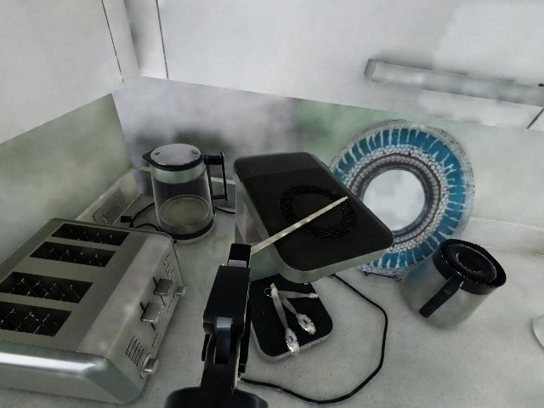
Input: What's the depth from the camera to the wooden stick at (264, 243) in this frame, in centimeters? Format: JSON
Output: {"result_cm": 28.8}
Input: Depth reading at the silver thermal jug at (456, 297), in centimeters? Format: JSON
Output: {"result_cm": 54.2}
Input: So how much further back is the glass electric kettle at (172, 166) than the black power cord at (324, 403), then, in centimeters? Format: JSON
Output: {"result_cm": 11.2}
